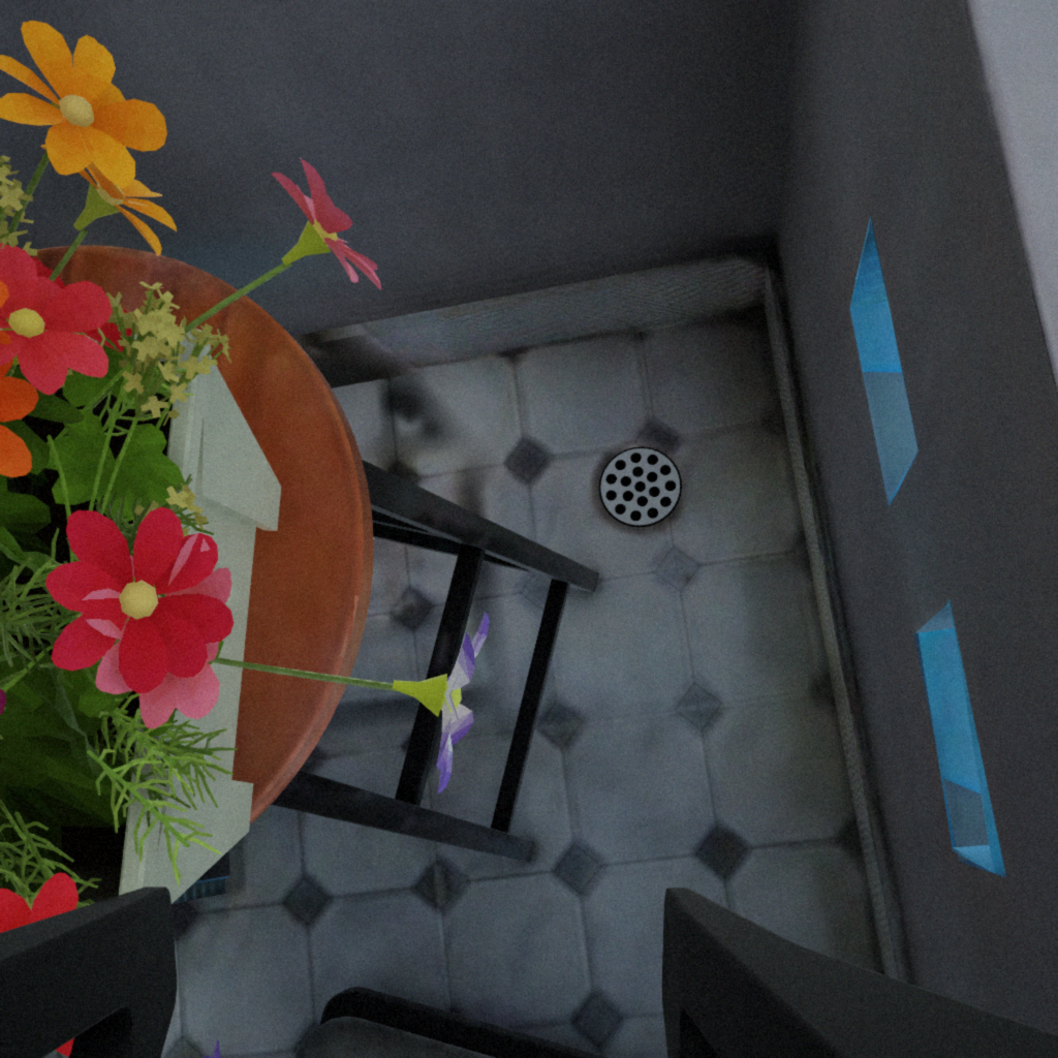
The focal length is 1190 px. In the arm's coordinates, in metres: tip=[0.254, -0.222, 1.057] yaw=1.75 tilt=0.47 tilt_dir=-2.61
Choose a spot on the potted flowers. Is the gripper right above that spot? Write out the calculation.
Potted flowers: pixel (84, 766)
Spot straight below the gripper: (703, 806)
Error right in the picture ≈ -0.128 m
Error up in the picture ≈ 0.022 m
Picture right, in the arm's axes = (cos(yaw), sin(yaw)) = (cos(1.75), sin(1.75)) = (-0.178, 0.984)
Picture up, in the arm's axes = (-sin(yaw), cos(yaw)) = (-0.984, -0.178)
Move = error right × picture right + error up × picture up = -0.128 × (-0.178, 0.984) + 0.022 × (-0.984, -0.178) = (0.001, -0.130) m
Goal = tip + move = (0.254, -0.222) + (0.001, -0.130) = (0.255, -0.352) m
Length of the move = √(0.001² + (-0.130)²) = 0.130 m
Lined up (within 0.02 m)? 0.130 ≥ 0.02, so no
